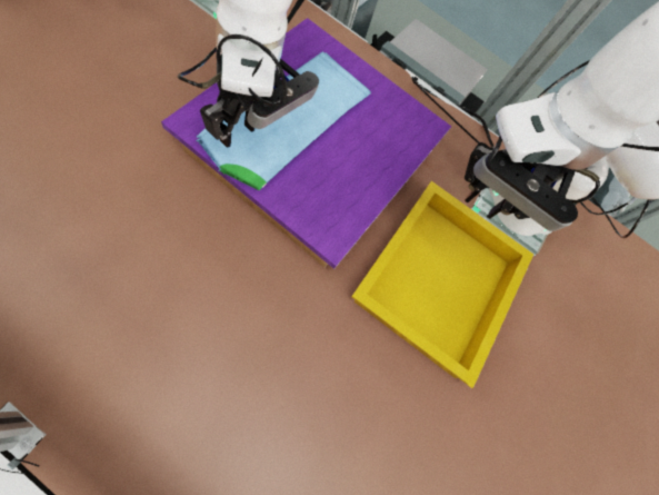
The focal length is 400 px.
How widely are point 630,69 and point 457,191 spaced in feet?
2.26

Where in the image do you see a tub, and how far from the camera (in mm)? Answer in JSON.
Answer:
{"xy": [418, 294], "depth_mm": 892}

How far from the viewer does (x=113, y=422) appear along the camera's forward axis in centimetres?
71.0

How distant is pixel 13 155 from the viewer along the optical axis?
823mm

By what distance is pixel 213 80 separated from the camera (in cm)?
52.2

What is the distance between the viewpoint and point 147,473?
2.286ft

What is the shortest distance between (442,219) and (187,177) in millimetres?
607

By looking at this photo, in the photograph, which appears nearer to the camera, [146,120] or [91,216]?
[91,216]

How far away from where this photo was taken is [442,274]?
3.019 feet

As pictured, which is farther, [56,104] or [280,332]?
[56,104]

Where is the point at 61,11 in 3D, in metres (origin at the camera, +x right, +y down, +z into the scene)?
(-0.667, -0.592, 0.962)

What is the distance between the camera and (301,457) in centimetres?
74.8

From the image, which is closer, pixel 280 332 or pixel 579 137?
pixel 579 137

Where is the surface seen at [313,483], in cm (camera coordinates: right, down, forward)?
(-2.7, 40.8, 73.9)

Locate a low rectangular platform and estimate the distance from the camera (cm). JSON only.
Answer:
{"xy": [315, 211], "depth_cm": 79.5}

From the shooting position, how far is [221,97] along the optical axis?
1.898ft

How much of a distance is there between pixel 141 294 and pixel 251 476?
0.38 metres

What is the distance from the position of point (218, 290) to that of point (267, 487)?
0.36m

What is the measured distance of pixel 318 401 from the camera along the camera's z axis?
784 mm
